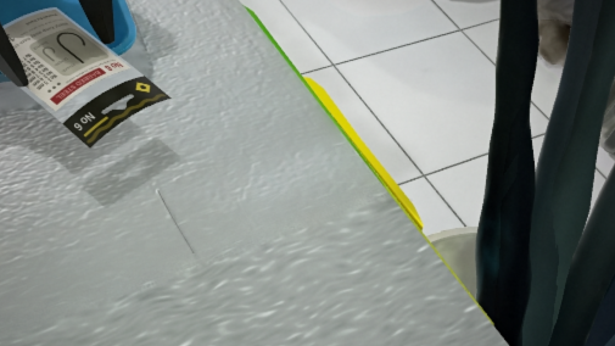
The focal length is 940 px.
Input: The surface at x=611, y=132 or the surface at x=129, y=34, which one's closer?
Output: That would be the surface at x=129, y=34.
Input: Compare the depth of the surface at x=257, y=22 and the surface at x=389, y=3. Which is farther?
Output: The more distant is the surface at x=389, y=3.
Input: Is the camera more than 1.1 meters away from the surface at x=364, y=72? (yes/no)
Output: Yes
Input: Work out how far the surface at x=611, y=132 is from the surface at x=257, y=22.
Output: approx 1.20 meters
Input: is the camera less than 1 meter away from the surface at x=288, y=20
(yes/no)
Output: No
Input: What's the 3D distance the surface at x=407, y=20 to the surface at x=389, y=3?
Output: roughly 0.06 meters
Input: How far are the surface at x=364, y=72 and the surface at x=288, y=20 from each other?
Output: 0.21 meters
